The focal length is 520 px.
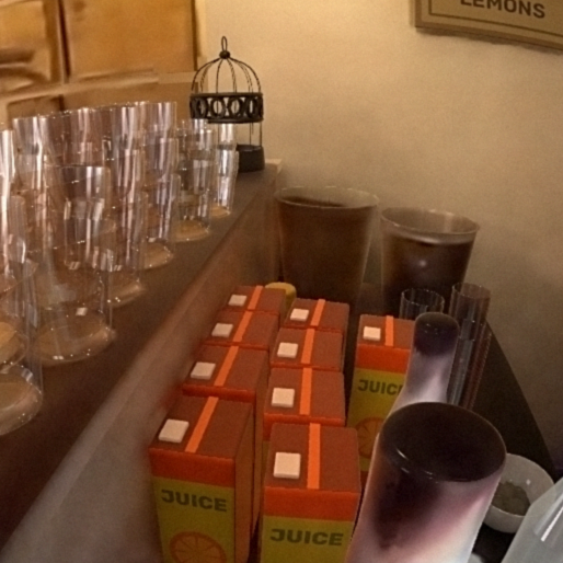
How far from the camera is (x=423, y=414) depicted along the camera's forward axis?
0.900 feet

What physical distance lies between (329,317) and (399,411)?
1.024 feet

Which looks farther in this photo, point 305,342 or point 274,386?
point 305,342

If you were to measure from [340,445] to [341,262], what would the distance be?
2.100ft

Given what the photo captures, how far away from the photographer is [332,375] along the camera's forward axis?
18.53 inches

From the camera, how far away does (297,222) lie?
975 mm

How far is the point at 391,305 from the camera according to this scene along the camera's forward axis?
982 millimetres

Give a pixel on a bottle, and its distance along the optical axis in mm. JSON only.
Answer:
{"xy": [555, 519], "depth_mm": 329}

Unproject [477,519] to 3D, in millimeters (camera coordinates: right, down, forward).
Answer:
(107, 120, 241)

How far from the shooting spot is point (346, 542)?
0.35 metres

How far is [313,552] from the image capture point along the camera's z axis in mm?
354

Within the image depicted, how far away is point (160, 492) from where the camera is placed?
1.244 feet

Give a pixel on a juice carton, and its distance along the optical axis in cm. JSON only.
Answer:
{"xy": [295, 478], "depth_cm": 33.9}

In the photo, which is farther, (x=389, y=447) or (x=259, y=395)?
(x=259, y=395)

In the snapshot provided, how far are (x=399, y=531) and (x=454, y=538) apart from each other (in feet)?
0.10

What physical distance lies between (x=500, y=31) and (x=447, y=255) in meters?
0.54

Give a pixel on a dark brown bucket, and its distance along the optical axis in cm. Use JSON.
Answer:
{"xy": [316, 222], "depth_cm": 95.6}

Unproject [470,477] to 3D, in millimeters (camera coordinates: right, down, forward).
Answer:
(94, 90, 228)

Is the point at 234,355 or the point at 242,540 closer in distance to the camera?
the point at 242,540

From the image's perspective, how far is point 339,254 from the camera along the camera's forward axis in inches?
38.72
